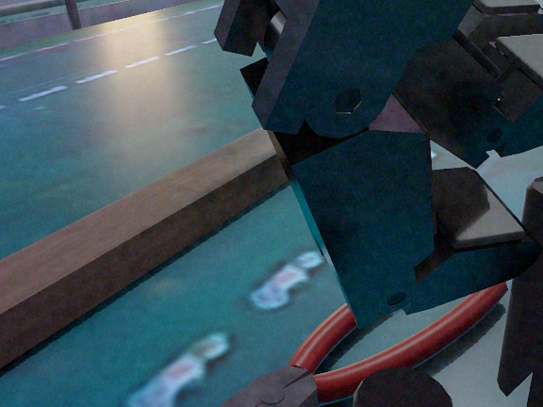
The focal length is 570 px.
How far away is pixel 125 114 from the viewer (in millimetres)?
544

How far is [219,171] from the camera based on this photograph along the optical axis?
1.103ft

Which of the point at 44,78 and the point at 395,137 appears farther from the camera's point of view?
the point at 44,78

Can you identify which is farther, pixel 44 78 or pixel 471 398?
pixel 44 78

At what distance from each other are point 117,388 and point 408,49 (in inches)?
7.15

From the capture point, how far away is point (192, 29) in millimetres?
952

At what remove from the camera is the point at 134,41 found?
2.933 feet

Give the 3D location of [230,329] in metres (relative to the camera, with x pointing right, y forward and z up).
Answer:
(-0.018, 0.244, -0.054)

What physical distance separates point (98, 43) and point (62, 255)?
0.722 metres

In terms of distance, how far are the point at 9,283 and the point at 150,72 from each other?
0.491 m

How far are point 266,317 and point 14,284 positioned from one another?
4.31 inches

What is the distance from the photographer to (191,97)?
0.577 metres

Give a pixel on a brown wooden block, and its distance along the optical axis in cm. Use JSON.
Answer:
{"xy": [67, 278], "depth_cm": 24.9}

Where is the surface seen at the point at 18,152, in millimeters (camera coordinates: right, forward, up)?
(-210, 473, 43)

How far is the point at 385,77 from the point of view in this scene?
87 mm

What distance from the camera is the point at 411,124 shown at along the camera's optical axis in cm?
10.0

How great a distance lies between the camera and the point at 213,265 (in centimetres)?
29.1

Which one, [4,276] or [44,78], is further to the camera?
[44,78]
